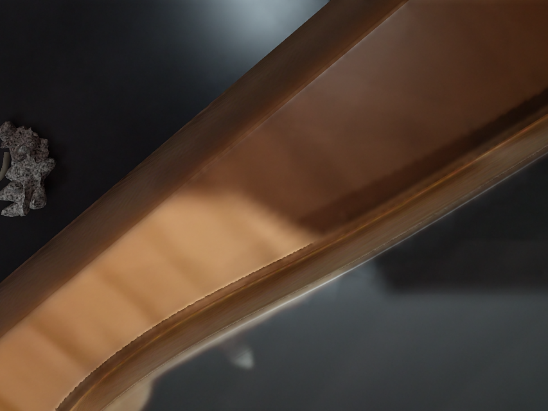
What distance is the spot at column 443, row 75 from the camera at? -> approx. 0.132 m
Find the depth of the spot at column 405, row 206. -> approx. 0.138 m
Tell me the distance from the camera to the spot at column 285, row 389. -> approx. 0.137 m
